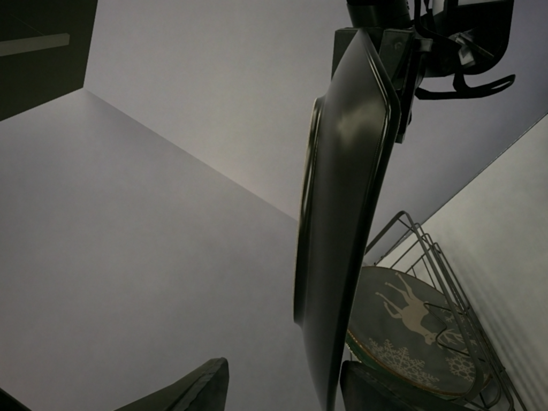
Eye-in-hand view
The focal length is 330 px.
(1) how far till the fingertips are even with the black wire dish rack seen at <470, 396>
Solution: about 119 millimetres
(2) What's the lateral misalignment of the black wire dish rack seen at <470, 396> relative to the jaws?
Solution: right: 184 millimetres
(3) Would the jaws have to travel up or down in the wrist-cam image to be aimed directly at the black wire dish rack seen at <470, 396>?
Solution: down
